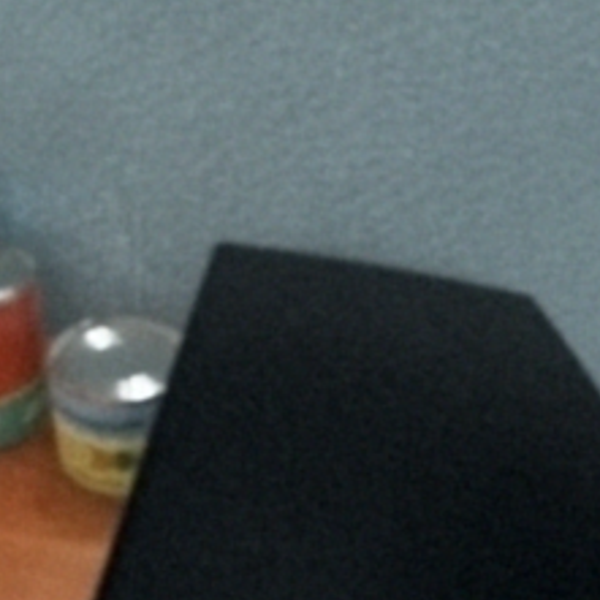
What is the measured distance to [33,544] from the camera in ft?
0.594

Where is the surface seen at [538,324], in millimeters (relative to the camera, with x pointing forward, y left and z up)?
(205, -100, -7)

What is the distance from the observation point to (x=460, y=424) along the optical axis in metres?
0.135

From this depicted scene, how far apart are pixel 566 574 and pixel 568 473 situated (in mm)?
35

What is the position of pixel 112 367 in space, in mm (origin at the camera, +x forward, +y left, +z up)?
(210, 78, -28)

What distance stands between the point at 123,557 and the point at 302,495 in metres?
0.039

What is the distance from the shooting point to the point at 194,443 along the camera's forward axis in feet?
0.366

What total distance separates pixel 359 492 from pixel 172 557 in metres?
0.043

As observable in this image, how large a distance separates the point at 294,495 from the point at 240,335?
63mm

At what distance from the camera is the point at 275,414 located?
12.6cm

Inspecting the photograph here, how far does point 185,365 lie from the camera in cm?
13.8

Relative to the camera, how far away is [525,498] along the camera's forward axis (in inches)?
4.50

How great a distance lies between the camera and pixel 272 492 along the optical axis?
10.3 centimetres

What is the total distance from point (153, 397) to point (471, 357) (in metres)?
0.118

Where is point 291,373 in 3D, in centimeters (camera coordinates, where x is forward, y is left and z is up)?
(14.3, 0.2, -2.0)

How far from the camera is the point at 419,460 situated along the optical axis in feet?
0.394

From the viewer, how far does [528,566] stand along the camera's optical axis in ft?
0.314

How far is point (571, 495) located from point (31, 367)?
8.82 inches
